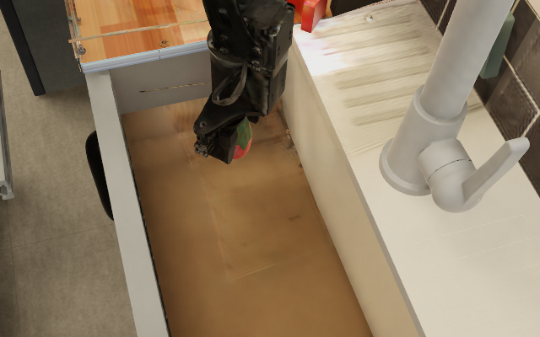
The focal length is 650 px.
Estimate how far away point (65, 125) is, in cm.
111.7
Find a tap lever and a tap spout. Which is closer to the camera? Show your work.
Tap lever: at (460, 195), depth ≈ 39.2 cm
Tap spout: at (478, 28), depth ≈ 33.2 cm
Compare the depths: 33.2 < 39.2
Closer to the camera: tap spout
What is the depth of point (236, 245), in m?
0.545
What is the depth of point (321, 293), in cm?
52.0
